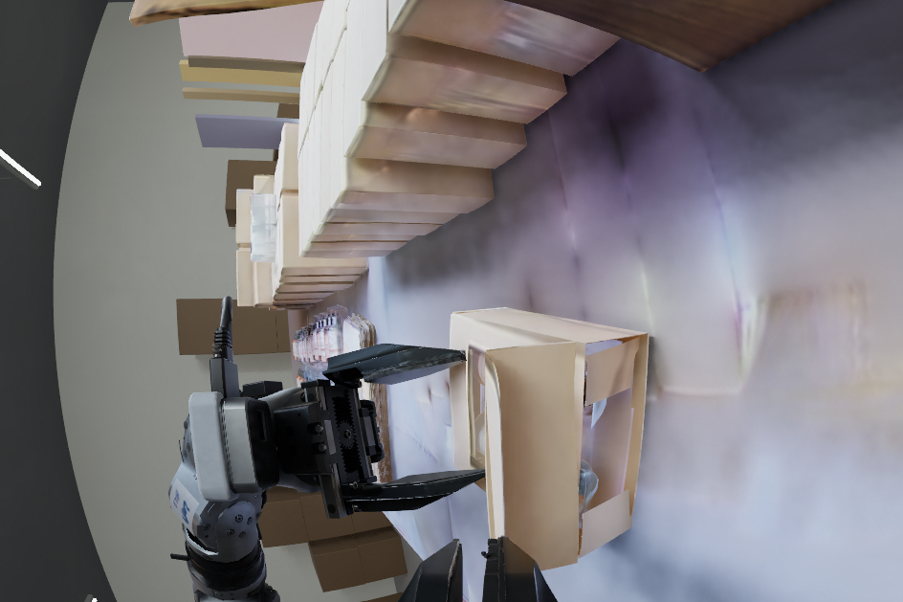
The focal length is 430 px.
Is the cardboard box near (x=533, y=452) higher or lower than the gripper's aim point in the wrist camera, and by what distance? Use centimeters.
Answer: up: 1.4
How far is the surface at (x=315, y=78) displaced sideways from the gripper fingers? Use centimeters.
Answer: left: 14.8
Test item: indicate whether the cardboard box near (x=533, y=452) is located left or right of the gripper.
Answer: right
Is the surface at (x=275, y=401) positioned to the left or right of the gripper in this frame?
Answer: left
